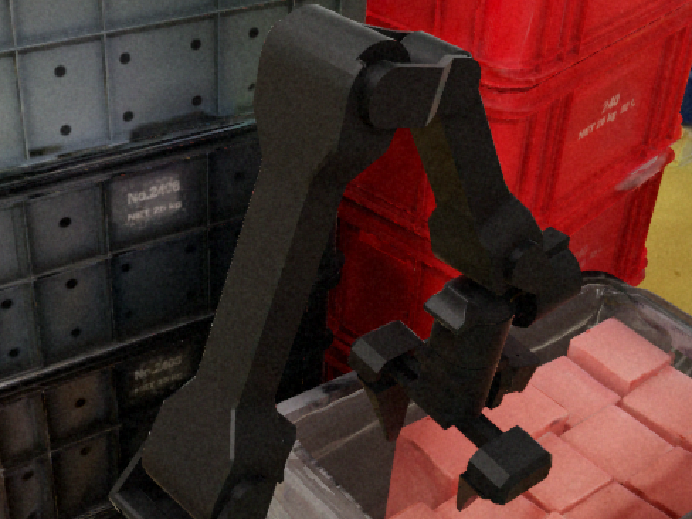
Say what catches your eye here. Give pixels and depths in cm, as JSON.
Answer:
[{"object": "pink block", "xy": [597, 437], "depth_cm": 121.9}]

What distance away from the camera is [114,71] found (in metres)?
1.021

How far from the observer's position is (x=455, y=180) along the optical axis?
732mm

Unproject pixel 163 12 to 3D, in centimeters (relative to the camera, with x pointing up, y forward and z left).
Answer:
(22.6, 101.8, 16.6)

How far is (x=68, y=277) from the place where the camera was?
112.4 cm

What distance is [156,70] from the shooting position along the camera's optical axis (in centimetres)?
104.5

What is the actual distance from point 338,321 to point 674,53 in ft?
1.930

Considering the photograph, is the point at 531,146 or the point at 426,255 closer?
the point at 531,146

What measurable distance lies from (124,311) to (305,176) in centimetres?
62.3

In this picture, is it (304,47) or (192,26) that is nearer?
(304,47)

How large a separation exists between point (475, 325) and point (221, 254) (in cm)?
46.1

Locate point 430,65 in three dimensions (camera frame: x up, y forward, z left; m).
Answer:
(0.105, 0.609, -0.046)

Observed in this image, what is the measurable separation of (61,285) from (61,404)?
0.516 ft

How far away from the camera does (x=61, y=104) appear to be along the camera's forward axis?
1.009 meters

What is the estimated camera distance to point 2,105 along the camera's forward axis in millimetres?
977

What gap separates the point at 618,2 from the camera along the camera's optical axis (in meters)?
1.332

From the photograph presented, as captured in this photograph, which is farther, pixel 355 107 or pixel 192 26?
pixel 192 26

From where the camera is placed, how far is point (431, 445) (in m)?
1.168
